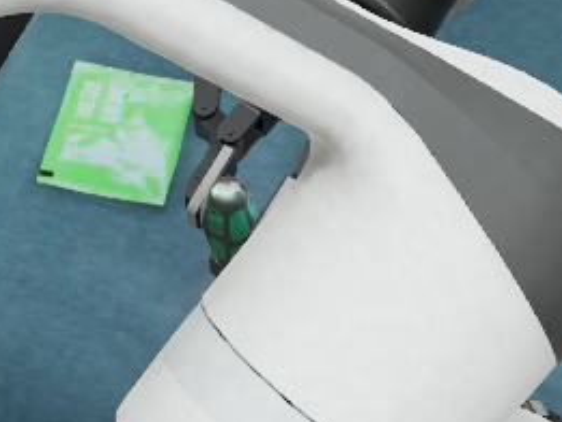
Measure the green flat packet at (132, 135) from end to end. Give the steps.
Real span ≈ 8.9 cm
Edges: (56, 118), (180, 147)
Apparent span = √((180 − 56)² + (147 − 118)²) = 127 px
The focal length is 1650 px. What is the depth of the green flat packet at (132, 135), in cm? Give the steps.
Depth = focal length × real span ÷ apparent span = 1650 × 8.9 ÷ 127 = 115.6 cm
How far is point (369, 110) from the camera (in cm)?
44.6
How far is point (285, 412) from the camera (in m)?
0.46
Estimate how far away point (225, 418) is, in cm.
47.0
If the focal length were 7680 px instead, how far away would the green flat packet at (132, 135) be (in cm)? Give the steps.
Depth = focal length × real span ÷ apparent span = 7680 × 8.9 ÷ 127 = 538.2 cm
